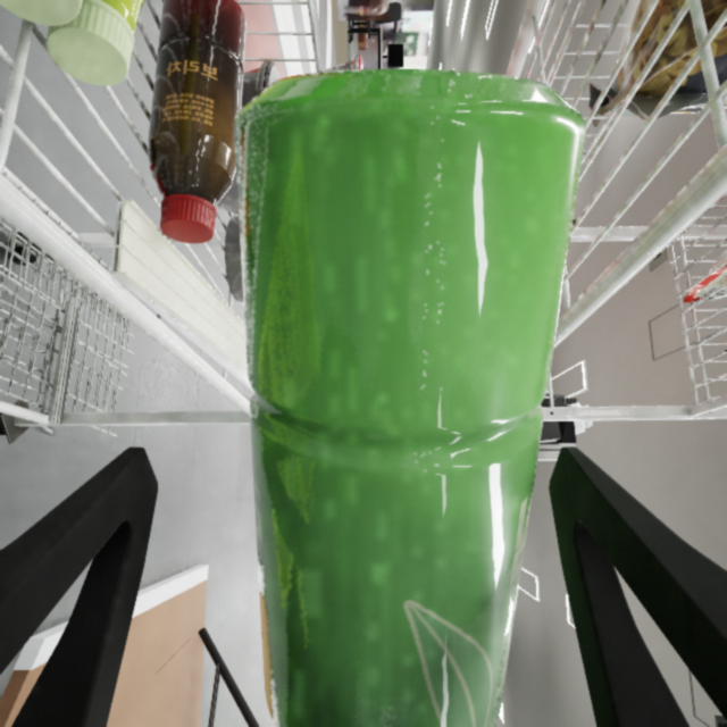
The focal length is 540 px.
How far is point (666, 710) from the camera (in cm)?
9.5
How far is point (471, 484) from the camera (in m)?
0.09
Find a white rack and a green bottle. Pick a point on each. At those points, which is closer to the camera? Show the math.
White rack: pixel (631, 259), depth ~ 25.7 cm
Green bottle: pixel (411, 617), depth ~ 9.3 cm
Depths: 9.3 < 25.7
Answer: green bottle
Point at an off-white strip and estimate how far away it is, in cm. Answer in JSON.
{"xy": [191, 294], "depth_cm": 39.5}
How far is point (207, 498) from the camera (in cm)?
166.7
